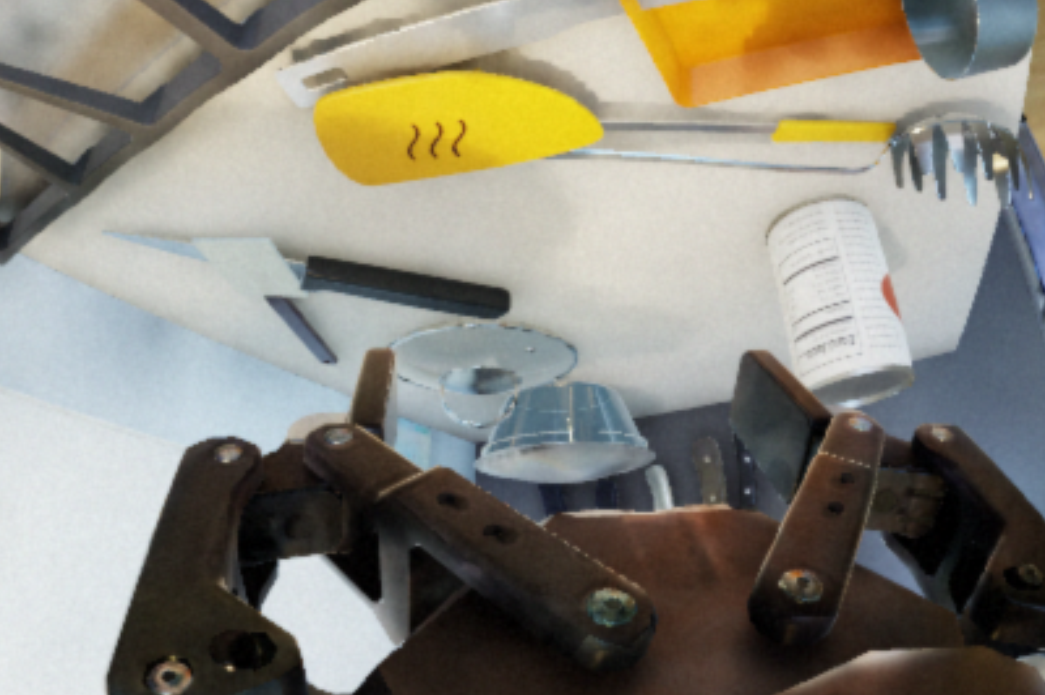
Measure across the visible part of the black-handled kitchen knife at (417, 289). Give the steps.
True size: about 15.2 cm
Opposite edges: (292, 270), (511, 304)
Size in pixels = sqrt((511 - 292)^2 + (304 - 270)^2) = 222 px
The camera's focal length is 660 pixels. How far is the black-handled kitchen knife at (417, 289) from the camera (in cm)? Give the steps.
Distance = focal length * true size / size in pixels = 660 * 15.2 / 222 = 45.2 cm
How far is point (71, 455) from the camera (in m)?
0.45
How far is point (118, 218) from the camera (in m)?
0.39
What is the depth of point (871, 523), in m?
0.11
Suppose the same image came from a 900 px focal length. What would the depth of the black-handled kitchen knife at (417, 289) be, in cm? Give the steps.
Distance = focal length * true size / size in pixels = 900 * 15.2 / 222 = 61.6 cm
